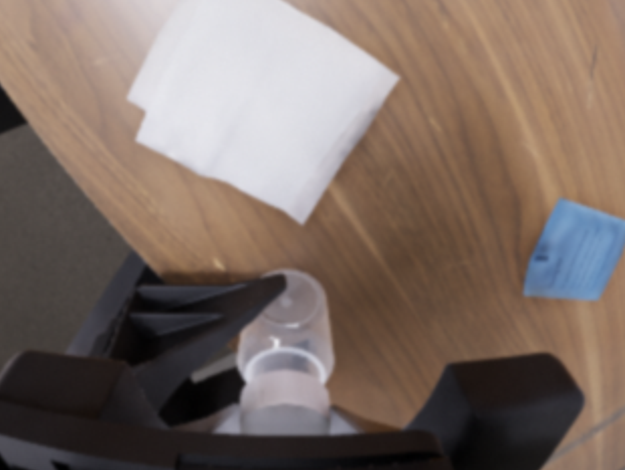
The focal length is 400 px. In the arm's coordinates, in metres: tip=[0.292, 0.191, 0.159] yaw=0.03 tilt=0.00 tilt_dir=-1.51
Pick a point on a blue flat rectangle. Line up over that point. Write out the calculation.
Blue flat rectangle: pixel (585, 255)
Spot straight below the gripper: (283, 297)
Offset right in the picture ≈ 0.197 m
Offset up in the picture ≈ 0.026 m
Picture right, in the arm's axes = (cos(yaw), sin(yaw)) = (cos(0.03), sin(0.03)) = (1.000, 0.030)
Picture up, in the arm's axes = (-sin(yaw), cos(yaw)) = (-0.030, 1.000)
Move = offset right × picture right + offset up × picture up = 0.197 × (1.000, 0.030) + 0.026 × (-0.030, 1.000) = (0.196, 0.032) m
Target = tip + move = (0.292, 0.191) + (0.196, 0.032) = (0.488, 0.223) m
Distance to move = √(0.196² + 0.032²) = 0.199 m
Lined up already (within 0.02 m)? 0.199 ≥ 0.02, so no
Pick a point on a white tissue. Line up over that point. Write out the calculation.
White tissue: pixel (248, 93)
Spot straight below the gripper: (283, 297)
Offset right in the picture ≈ -0.016 m
Offset up in the picture ≈ 0.112 m
Picture right, in the arm's axes = (cos(yaw), sin(yaw)) = (cos(0.03), sin(0.03)) = (1.000, 0.030)
Picture up, in the arm's axes = (-sin(yaw), cos(yaw)) = (-0.030, 1.000)
Move = offset right × picture right + offset up × picture up = -0.016 × (1.000, 0.030) + 0.112 × (-0.030, 1.000) = (-0.019, 0.112) m
Target = tip + move = (0.292, 0.191) + (-0.019, 0.112) = (0.273, 0.303) m
Distance to move = √((-0.019)² + 0.112²) = 0.114 m
Lined up already (within 0.02 m)? 0.114 ≥ 0.02, so no
